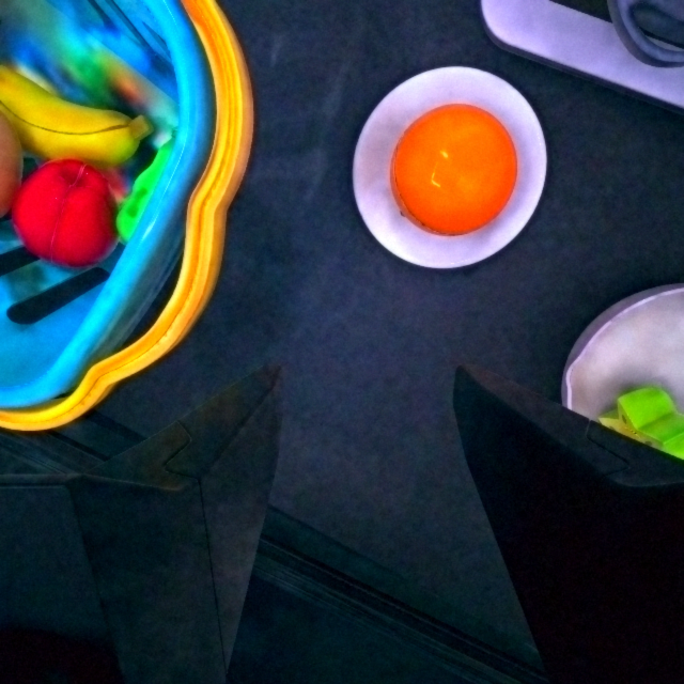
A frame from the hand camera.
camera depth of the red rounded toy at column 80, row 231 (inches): 9.8
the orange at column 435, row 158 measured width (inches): 2.2
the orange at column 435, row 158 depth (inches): 8.3
